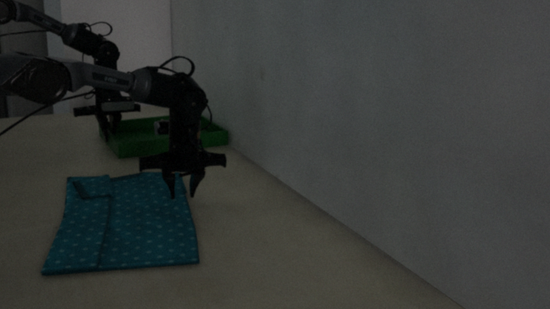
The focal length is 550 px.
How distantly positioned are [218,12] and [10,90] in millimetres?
771

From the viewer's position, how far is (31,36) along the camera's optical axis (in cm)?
255.4

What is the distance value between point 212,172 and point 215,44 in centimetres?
39.2

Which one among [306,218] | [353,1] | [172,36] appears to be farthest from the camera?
[172,36]

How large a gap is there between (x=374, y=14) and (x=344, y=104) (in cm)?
17.7

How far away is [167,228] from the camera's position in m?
1.00

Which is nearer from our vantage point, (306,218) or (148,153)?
(306,218)

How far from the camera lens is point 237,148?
57.15 inches

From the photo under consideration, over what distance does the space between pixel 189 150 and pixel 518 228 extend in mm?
581

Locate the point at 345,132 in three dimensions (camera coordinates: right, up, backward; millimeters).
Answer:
(127, 40, -990)

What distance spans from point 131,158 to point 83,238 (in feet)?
1.48

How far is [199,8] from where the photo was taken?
1.56 meters

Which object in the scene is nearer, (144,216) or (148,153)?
(144,216)

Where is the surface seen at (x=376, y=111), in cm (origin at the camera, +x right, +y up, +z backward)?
(16.7, 7.1, -90.0)

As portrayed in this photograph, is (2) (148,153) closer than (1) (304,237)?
No

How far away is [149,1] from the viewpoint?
5.894 feet

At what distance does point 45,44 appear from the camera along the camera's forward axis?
2.59 meters

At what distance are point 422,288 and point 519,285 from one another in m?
0.17

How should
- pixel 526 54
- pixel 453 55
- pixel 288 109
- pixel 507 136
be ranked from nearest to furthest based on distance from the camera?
pixel 526 54
pixel 507 136
pixel 453 55
pixel 288 109

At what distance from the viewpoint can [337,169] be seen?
1029 millimetres

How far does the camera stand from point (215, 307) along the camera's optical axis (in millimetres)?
777

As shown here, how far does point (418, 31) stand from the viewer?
2.579ft

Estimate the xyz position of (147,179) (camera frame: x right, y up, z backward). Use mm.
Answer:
(-276, -54, -1211)
